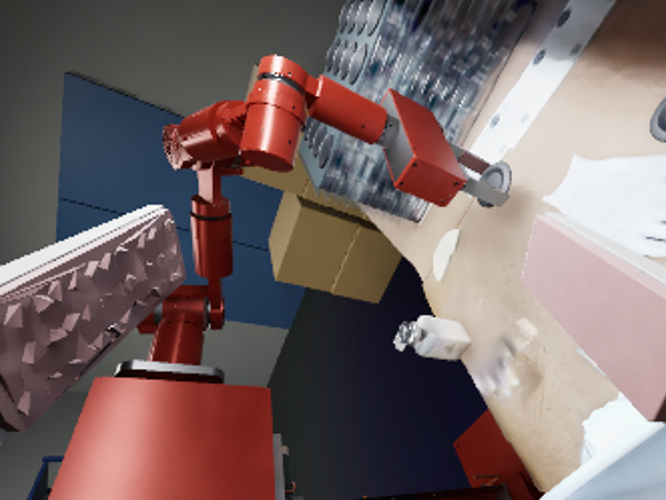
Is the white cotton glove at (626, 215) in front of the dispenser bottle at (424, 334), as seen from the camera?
yes
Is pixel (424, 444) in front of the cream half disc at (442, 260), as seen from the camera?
no
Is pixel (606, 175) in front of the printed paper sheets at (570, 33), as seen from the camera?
yes
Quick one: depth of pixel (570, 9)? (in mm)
549 millimetres
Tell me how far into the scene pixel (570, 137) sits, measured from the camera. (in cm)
47.5 centimetres
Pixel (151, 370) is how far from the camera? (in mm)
544 millimetres
